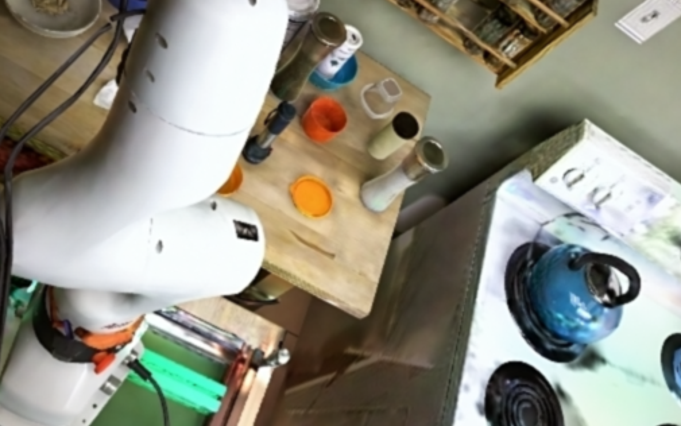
<question>What is the true 3D distance from the blue kettle near <557, 282> to the white bowl near <70, 20>? [m] Just the number.</question>
<answer>1.0</answer>
<question>Depth reading at the orange cup near <320, 116>? [m] Just the number.</question>
<answer>1.3</answer>
<question>Say whether the orange lid near <308, 196> is located less than 0.58 meters from the camera that shot this. (Y/N)</question>
<answer>N</answer>
<question>what is distance between the orange lid near <308, 196> and the orange cup near <320, 116>
[m] Just the number.</question>
<answer>0.2</answer>
<question>Compare the depth of the blue kettle near <557, 282> and the white bowl near <70, 20>; which is closer to the camera?</question>
<answer>white bowl</answer>
<question>Camera distance of the surface at <38, 200>? [m] Just the number.</question>
<answer>0.6</answer>
<question>How far into the scene is the surface at <341, 0>, counting from the camera? [m] Just the number.</question>
<answer>1.3</answer>
<question>In this picture, how far from the camera is the surface at <344, 161>? [m] Just the number.</question>
<answer>1.2</answer>
